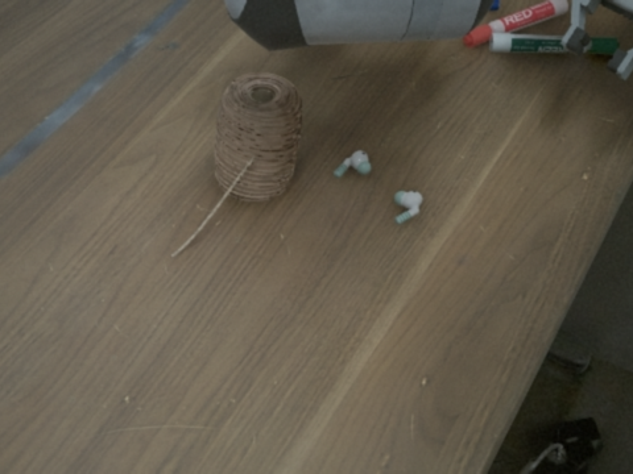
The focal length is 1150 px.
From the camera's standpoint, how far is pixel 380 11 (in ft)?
2.364

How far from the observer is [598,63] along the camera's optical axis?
3.634 feet

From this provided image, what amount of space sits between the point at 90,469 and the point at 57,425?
0.044 m

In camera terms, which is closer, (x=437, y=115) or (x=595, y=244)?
(x=595, y=244)

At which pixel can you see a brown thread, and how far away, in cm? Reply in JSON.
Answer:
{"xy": [264, 173], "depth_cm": 92.6}

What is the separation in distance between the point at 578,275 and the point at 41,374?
1.365 feet

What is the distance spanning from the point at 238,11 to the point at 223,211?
0.248 m

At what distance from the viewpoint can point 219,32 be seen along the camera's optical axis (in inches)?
44.08

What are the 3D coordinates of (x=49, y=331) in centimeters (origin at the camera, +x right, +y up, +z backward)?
(-19.6, -6.9, -84.2)

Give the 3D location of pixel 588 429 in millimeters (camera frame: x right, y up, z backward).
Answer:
(437, -310, -1847)

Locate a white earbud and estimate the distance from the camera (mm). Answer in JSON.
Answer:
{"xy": [401, 199], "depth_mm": 945}

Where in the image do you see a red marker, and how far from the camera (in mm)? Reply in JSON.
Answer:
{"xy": [546, 9], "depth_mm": 1143}

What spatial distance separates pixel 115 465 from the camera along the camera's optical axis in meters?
0.763

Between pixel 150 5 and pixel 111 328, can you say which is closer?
pixel 111 328

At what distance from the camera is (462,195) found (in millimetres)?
966

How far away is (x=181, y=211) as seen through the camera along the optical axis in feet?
3.079

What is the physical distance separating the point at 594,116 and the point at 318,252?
1.022 ft

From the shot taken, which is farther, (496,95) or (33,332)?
(496,95)

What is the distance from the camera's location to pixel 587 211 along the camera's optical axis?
37.72 inches

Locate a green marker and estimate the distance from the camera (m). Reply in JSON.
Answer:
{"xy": [522, 41], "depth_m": 1.103}

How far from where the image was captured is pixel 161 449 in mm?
773
